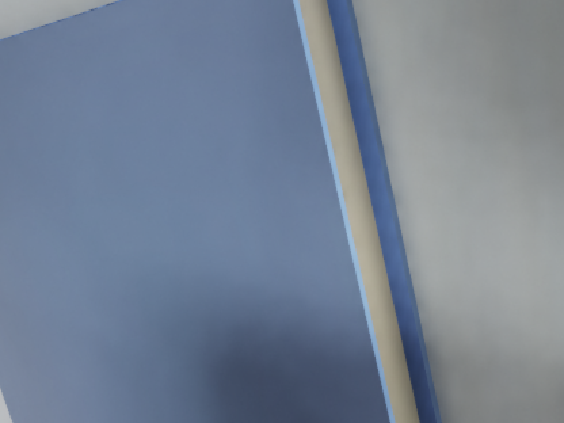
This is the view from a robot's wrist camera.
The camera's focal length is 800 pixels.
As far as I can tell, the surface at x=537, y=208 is 4.7 inches from the camera.
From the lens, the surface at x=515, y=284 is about 4.9 inches away.
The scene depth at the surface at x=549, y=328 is 4.9 inches.
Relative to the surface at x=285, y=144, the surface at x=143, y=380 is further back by 2.1 inches.
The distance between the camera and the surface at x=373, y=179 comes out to 5.2 inches.
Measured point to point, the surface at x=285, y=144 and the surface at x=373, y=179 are 0.6 inches apart.
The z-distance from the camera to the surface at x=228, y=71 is 5.2 inches.
